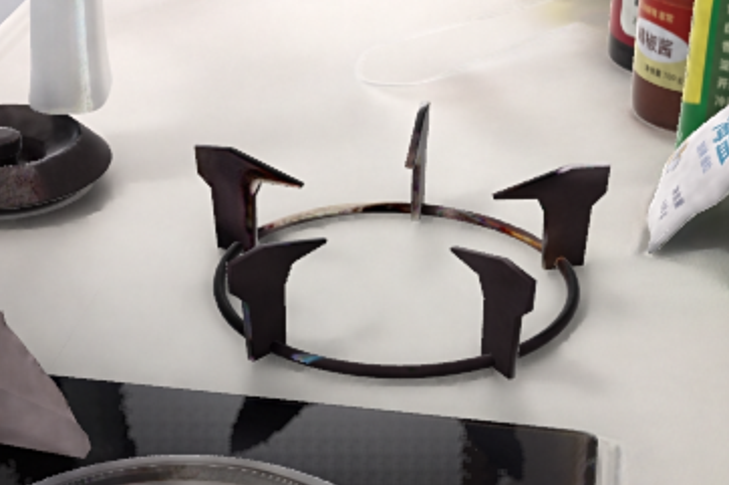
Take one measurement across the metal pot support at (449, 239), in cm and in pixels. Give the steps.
Actual span ≈ 20.8 cm
Edges: (215, 236), (585, 242)
Apparent span = √((585 - 215)² + (242 - 236)²) = 370 px
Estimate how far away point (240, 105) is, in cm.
116.8
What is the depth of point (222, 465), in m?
0.754
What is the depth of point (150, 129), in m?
1.132
